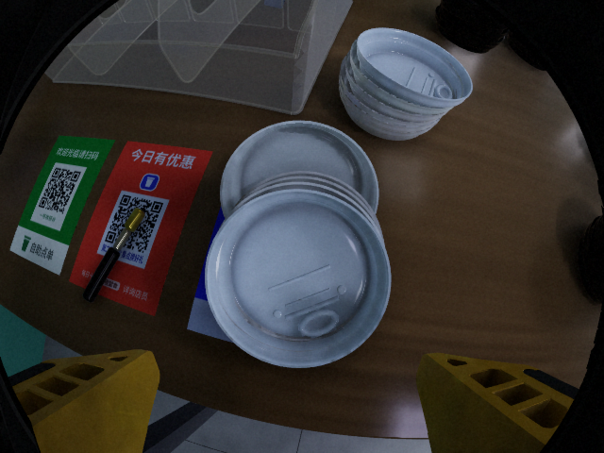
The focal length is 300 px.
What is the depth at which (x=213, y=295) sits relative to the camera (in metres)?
0.135

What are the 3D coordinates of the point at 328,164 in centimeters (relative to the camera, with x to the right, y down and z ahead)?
(1.5, -3.4, 16.1)

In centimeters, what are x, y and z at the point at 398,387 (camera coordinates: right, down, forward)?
(5.6, 9.4, 15.2)

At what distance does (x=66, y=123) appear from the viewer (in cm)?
21.9

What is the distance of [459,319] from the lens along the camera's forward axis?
165 millimetres

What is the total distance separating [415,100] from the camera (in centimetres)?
15.3

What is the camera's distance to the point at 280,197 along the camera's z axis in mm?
132

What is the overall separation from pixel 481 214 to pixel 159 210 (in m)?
0.225

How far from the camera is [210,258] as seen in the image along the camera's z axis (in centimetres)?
13.0

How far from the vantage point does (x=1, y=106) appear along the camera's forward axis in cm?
0.9

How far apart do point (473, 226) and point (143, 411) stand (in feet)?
0.698

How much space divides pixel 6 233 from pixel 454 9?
48.1 cm

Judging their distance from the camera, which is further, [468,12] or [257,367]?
[468,12]

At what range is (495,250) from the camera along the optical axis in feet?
0.592

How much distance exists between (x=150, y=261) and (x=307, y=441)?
1186 mm

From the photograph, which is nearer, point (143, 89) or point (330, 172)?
point (330, 172)

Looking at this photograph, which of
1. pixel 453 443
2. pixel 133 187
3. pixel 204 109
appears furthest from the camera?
pixel 204 109
